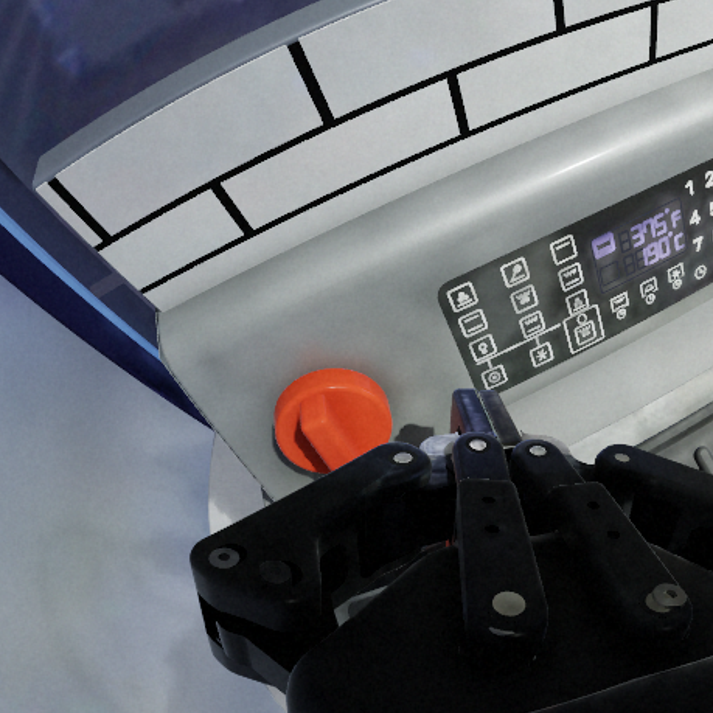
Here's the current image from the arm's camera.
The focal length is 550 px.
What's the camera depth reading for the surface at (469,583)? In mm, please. 77mm
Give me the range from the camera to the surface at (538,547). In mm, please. 93mm
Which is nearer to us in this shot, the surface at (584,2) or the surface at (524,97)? the surface at (584,2)
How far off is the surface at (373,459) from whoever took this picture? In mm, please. 120mm
